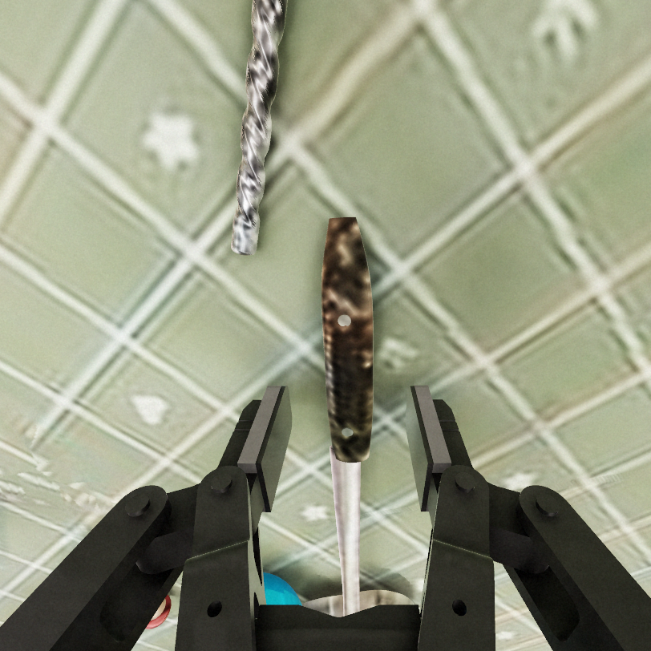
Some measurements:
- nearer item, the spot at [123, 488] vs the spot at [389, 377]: The spot at [389, 377].
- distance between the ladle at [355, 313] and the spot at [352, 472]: 6.9 cm.
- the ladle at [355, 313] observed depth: 11.0 cm.
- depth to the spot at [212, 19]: 9.0 cm.
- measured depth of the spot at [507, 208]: 10.2 cm.
